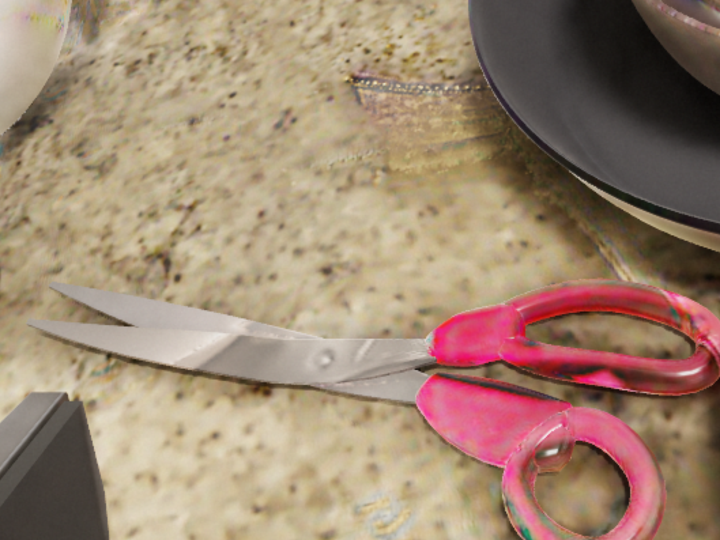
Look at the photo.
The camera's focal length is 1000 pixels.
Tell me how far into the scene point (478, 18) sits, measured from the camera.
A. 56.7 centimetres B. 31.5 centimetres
B. 31.5 centimetres
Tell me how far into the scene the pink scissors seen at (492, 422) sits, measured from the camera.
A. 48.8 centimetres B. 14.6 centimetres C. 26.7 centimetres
C. 26.7 centimetres
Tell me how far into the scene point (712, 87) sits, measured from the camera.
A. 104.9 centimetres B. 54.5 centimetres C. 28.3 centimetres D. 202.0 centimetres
C. 28.3 centimetres
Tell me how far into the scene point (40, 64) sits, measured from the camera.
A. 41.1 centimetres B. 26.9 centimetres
A. 41.1 centimetres
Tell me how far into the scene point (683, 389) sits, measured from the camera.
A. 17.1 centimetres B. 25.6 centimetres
B. 25.6 centimetres
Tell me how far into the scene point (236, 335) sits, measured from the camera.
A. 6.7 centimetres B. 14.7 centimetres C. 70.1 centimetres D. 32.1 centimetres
D. 32.1 centimetres
